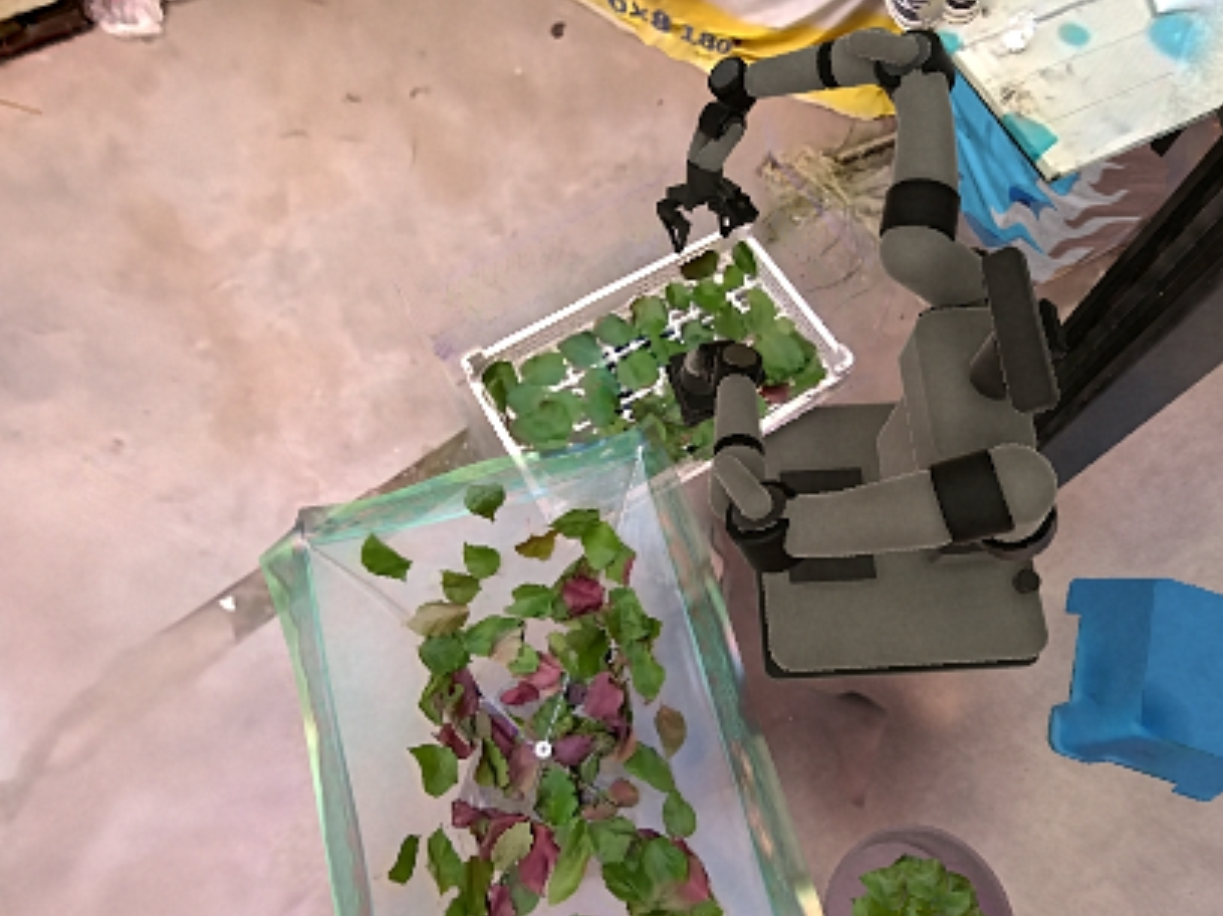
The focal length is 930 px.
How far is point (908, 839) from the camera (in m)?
1.58
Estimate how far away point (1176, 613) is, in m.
1.53
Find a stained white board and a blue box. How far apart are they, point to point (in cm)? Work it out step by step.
Stained white board: pixel (1128, 22), depth: about 162.4 cm
Blue box: pixel (1197, 667), depth: about 149.4 cm
Offset in the image plane: about 108.9 cm
Depth offset = 162.4 - 149.4 = 13.0 cm
Total distance = sqrt(offset in the image plane^2 + depth offset^2) = sqrt(108.9^2 + 13.0^2) = 109.7 cm
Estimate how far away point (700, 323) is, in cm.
174.7
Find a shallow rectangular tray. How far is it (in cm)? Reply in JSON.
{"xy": [760, 851], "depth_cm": 117.8}
